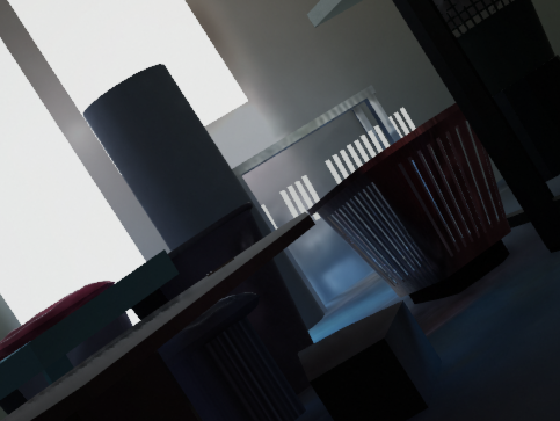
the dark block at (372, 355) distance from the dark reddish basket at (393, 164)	2.3 feet
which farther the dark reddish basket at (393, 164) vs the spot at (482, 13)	the spot at (482, 13)
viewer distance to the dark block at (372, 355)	5.0 feet
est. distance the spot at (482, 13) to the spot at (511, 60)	0.5 feet
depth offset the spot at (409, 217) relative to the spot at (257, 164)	-3.8 feet
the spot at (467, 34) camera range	9.8 feet
